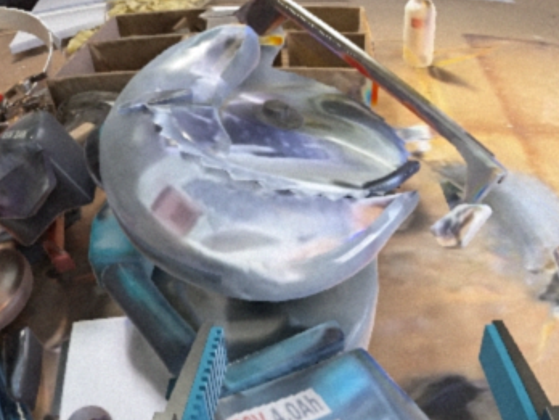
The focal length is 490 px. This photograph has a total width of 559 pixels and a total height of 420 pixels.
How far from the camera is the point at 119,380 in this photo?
312mm

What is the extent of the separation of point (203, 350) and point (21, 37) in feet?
2.931

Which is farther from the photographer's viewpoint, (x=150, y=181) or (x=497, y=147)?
(x=497, y=147)

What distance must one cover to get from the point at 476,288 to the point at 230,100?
0.241m

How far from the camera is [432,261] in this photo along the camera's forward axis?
1.301ft

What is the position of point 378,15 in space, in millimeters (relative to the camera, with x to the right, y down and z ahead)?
(168, -344, 807)

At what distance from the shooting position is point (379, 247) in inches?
10.02

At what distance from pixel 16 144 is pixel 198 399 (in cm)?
28.2

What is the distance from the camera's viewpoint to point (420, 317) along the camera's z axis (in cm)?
35.7

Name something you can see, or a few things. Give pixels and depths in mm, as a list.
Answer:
- circular saw [230,203]: 247 mm

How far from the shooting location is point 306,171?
0.269 m

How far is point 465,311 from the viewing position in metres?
0.357

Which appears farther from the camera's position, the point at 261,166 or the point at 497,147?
the point at 497,147

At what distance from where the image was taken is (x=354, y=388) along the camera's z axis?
23.3cm

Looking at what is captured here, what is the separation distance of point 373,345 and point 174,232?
180 millimetres

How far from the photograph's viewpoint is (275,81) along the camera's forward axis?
36.7 centimetres

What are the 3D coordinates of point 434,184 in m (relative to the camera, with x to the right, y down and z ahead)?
(0.153, -0.026, 0.468)

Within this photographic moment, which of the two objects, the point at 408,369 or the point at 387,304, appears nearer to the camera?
the point at 408,369
